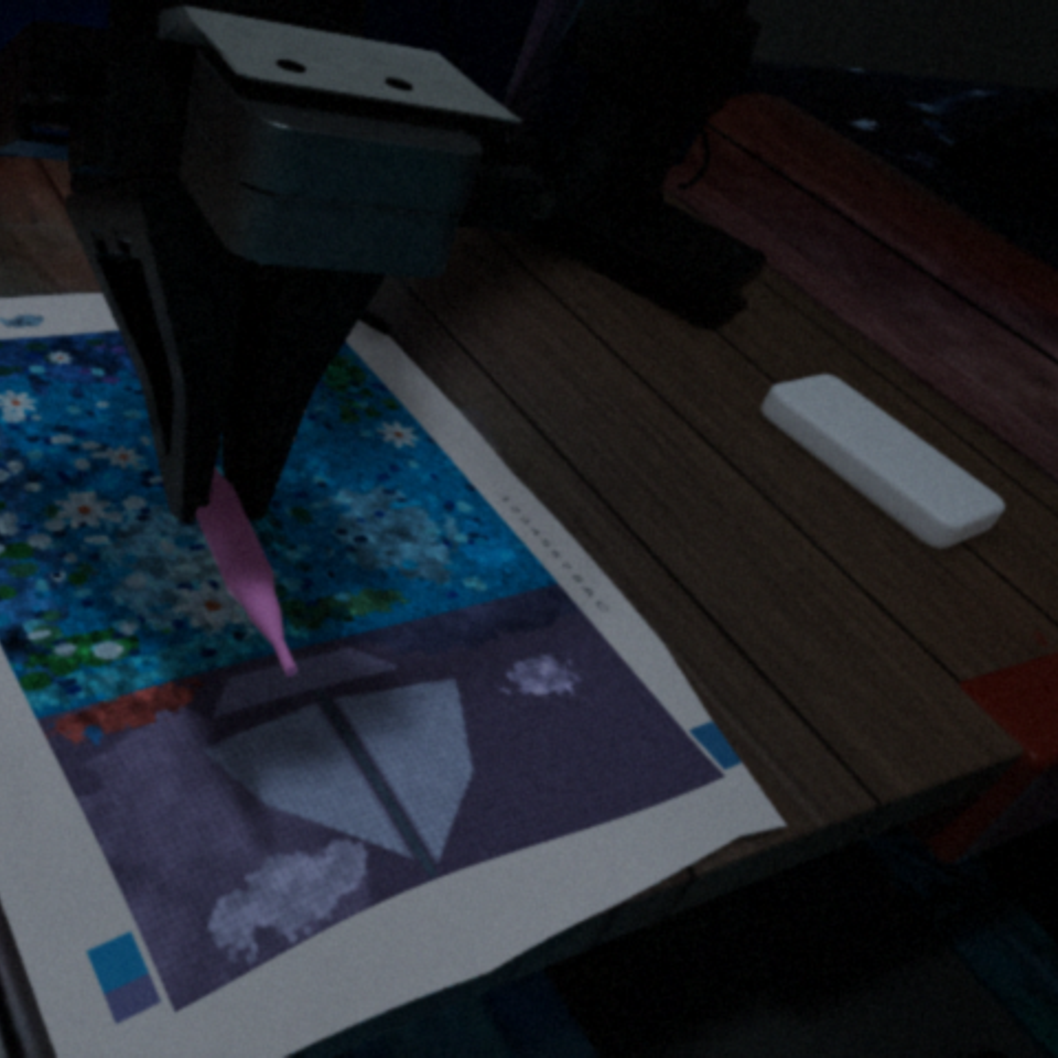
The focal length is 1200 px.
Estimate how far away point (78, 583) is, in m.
0.385
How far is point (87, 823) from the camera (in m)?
0.317
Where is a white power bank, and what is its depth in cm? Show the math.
Location: (913, 472)
Opposite edges: (780, 383), (979, 533)
Size in pixels = sqrt((979 - 780)^2 + (533 - 383)^2) = 249 px
Real size: about 11.9 cm
Distance = focal length * real size / size in pixels = 1200 * 11.9 / 249 = 57.3 cm
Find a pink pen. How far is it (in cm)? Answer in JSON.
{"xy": [236, 532], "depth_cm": 27.7}
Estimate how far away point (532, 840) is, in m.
0.355
